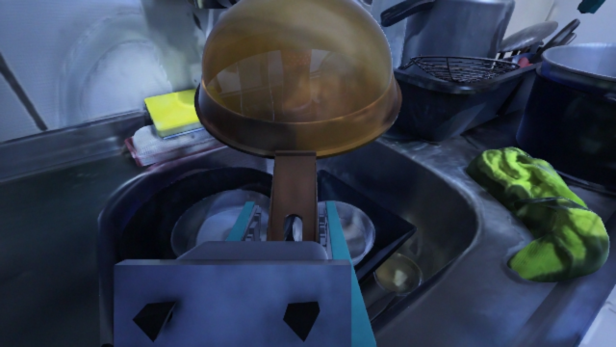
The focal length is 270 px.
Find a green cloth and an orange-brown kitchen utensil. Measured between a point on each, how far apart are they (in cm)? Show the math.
Green cloth: at (511, 170), depth ~ 33.4 cm
Orange-brown kitchen utensil: at (315, 82), depth ~ 16.9 cm
Gap in the image plane ~ 25.3 cm
Depth gap = 33.4 - 16.9 = 16.5 cm
Straight-line distance = sqrt(gap in the image plane**2 + depth gap**2) = sqrt(25.3**2 + 16.5**2) = 30.2 cm
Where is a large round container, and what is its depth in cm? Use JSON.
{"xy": [595, 61], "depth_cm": 44.9}
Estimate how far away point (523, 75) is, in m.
0.414
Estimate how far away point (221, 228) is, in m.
0.385
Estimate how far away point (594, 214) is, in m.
0.265
